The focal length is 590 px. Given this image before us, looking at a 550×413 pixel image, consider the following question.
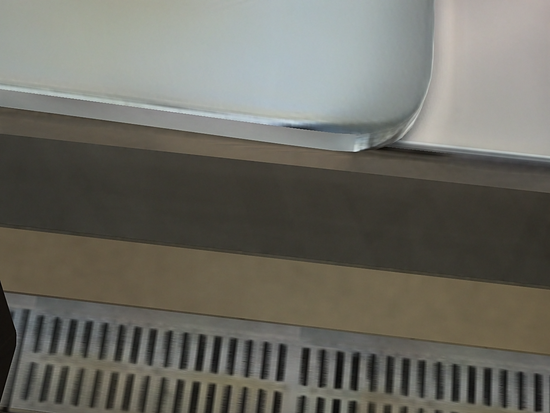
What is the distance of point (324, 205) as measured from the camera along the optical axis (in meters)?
0.930

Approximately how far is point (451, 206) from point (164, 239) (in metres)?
0.454

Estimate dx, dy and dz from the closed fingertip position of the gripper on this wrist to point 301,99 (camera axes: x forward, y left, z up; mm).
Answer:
(168, -4, 59)

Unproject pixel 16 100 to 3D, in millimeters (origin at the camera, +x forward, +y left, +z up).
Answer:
(263, 116, 47)

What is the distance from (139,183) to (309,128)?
28.64 inches

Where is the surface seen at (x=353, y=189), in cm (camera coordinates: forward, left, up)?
(93.7, -12.6, 2.6)

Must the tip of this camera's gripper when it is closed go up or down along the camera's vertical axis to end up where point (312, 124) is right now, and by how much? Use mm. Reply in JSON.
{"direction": "up", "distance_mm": 47}

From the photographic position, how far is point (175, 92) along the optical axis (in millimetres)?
251

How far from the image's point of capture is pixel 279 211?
0.928m

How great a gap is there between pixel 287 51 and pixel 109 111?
0.271ft

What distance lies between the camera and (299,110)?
0.249 metres

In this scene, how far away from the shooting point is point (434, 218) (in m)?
0.926

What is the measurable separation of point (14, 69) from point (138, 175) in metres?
0.697

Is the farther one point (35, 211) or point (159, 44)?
point (35, 211)

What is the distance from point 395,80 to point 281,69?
0.049m

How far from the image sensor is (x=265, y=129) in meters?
0.255

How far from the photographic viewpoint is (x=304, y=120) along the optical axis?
9.76 inches

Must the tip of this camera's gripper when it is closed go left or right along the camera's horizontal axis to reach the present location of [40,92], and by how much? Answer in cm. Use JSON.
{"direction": "left", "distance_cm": 10.8}

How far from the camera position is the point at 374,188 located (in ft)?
3.076

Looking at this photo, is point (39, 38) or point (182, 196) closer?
point (39, 38)

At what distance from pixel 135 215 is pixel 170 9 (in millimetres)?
695

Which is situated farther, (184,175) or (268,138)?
(184,175)

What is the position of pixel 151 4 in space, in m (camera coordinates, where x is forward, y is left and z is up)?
(0.261, 0.055, 0.090)

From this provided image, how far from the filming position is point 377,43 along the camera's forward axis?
0.257 m

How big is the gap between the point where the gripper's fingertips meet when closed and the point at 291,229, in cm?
83.9
